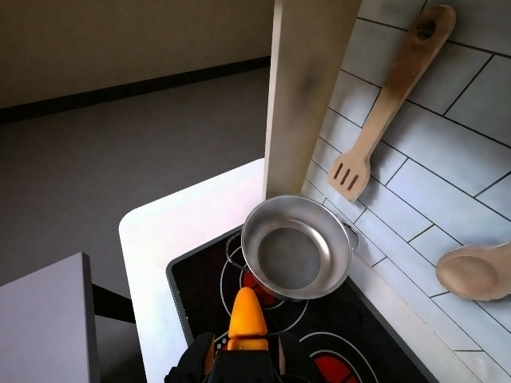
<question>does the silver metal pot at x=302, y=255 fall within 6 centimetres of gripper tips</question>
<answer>no</answer>
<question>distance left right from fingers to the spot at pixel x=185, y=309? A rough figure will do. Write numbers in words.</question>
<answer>left seven centimetres</answer>
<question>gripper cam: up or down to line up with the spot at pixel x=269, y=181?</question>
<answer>up</answer>
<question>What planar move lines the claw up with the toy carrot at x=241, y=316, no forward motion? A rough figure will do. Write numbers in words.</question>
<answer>left one centimetre / up one centimetre</answer>
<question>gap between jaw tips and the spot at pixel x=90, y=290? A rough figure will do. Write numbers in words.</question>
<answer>thirty-five centimetres</answer>
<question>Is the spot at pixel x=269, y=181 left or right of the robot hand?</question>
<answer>right</answer>
